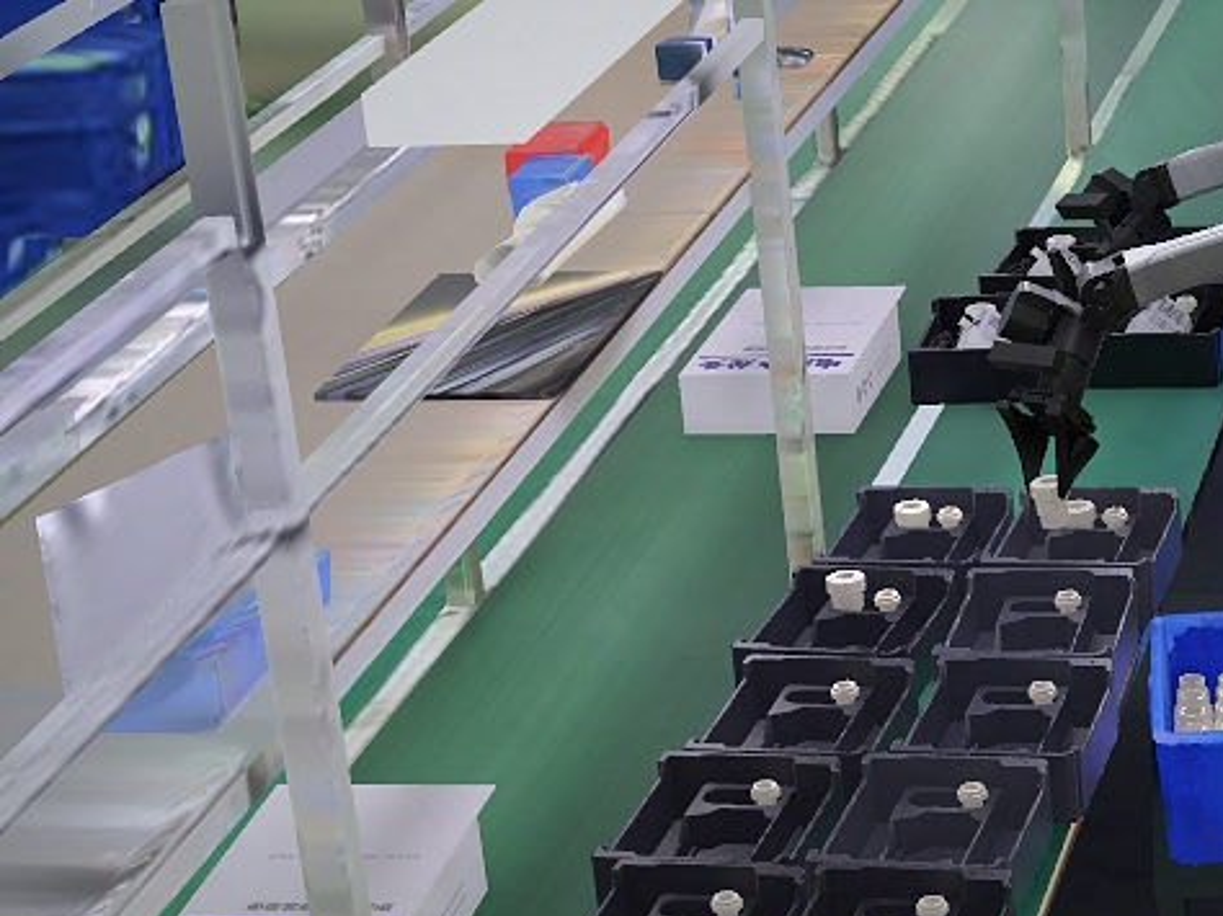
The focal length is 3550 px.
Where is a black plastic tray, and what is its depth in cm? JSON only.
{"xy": [989, 625], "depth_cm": 422.8}
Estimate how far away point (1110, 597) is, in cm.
417.0
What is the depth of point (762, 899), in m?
3.529
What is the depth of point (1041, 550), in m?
4.452
